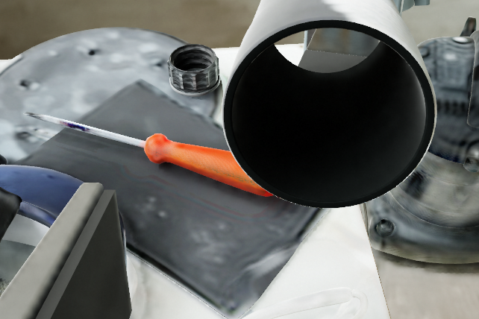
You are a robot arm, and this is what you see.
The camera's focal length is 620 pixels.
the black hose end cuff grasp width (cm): 5
